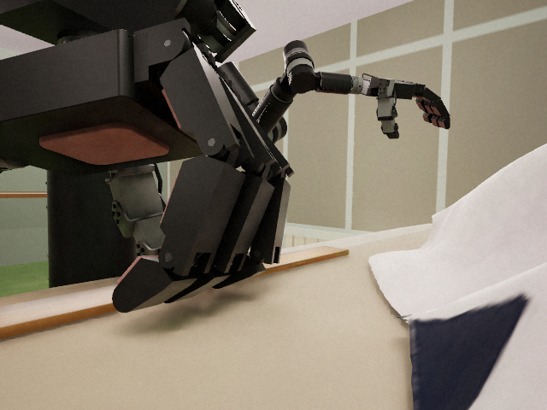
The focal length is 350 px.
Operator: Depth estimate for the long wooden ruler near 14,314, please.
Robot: 17.6 cm
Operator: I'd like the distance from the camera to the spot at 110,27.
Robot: 64.7 cm
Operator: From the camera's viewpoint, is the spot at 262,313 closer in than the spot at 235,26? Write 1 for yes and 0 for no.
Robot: 1
